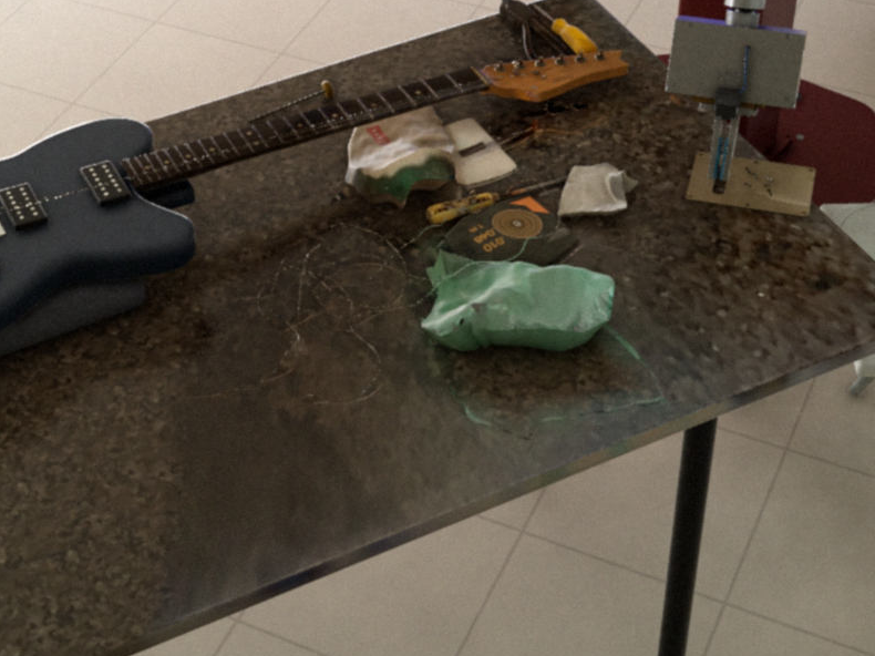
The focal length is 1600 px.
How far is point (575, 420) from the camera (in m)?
1.615
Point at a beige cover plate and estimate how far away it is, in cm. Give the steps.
Location: (783, 200)
Endpoints: (691, 175), (811, 193)
Size in the image = sqrt((811 - 691)**2 + (193 - 175)**2) = 121 px
True size ~ 13.8 cm
Depth = focal length * true size / size in the image = 1600 * 13.8 / 121 = 182.5 cm
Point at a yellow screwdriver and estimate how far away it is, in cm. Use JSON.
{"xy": [440, 215], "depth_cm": 183.5}
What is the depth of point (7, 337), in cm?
170.1
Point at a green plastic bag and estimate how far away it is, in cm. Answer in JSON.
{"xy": [483, 303], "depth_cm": 165.2}
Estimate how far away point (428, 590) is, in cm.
239.5
